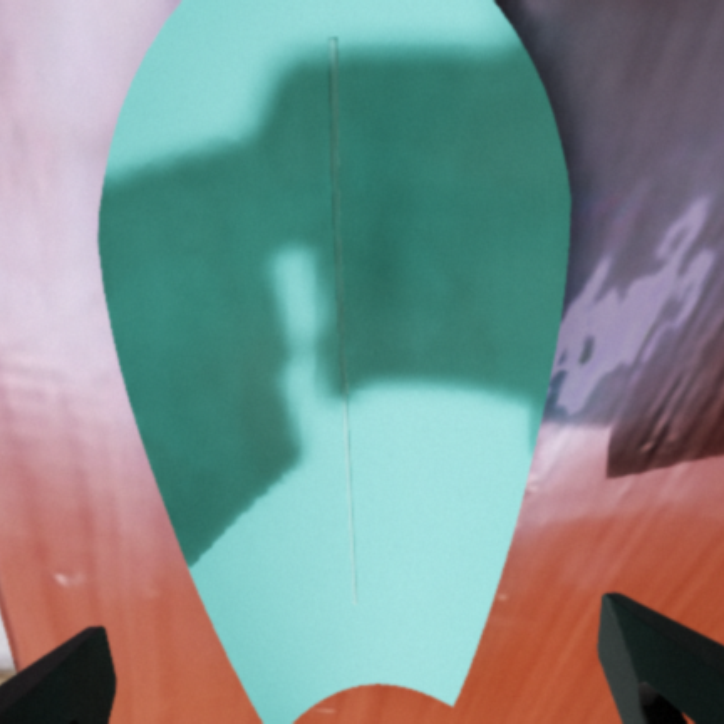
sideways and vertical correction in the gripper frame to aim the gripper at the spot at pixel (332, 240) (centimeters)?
left 0.4 centimeters, up 7.0 centimeters

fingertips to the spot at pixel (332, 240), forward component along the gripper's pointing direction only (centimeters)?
1.5 centimeters

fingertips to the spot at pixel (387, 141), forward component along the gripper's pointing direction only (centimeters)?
0.9 centimeters

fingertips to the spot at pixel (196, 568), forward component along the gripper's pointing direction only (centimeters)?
1.8 centimeters

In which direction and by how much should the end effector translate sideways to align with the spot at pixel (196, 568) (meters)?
left 0.033 meters

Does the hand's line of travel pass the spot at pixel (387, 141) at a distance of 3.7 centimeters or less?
no

